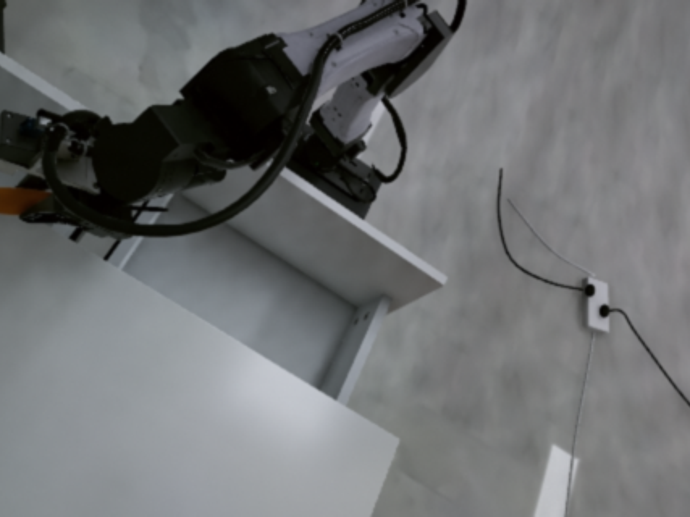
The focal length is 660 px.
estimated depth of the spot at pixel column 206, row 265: 92 cm
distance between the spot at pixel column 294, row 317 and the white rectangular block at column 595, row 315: 129 cm
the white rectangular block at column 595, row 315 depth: 196 cm
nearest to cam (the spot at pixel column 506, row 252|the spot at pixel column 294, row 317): The spot at pixel column 294, row 317
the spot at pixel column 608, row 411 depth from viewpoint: 190 cm
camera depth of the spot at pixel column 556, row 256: 201 cm
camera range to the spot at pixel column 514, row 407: 177 cm
